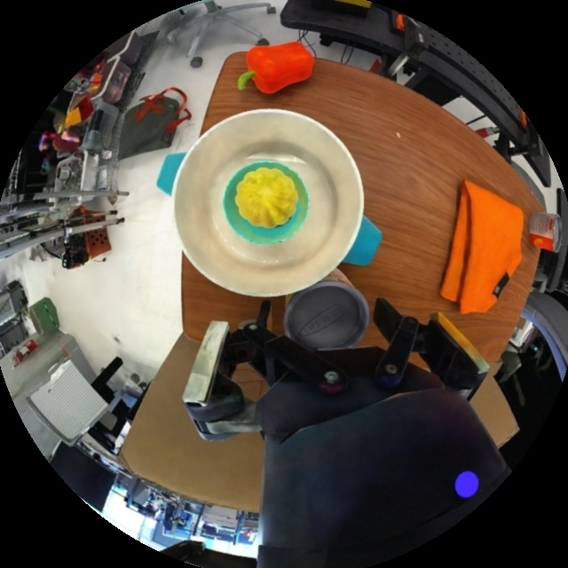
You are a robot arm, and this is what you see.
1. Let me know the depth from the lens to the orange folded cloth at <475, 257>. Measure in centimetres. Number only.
15.8
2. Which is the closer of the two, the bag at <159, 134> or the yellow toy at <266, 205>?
yellow toy
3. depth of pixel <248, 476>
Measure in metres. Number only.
0.124
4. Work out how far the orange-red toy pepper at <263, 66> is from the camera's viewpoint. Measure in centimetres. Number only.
9.2
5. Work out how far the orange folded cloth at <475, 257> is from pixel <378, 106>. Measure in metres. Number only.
0.193
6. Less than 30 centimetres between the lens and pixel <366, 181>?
Yes.
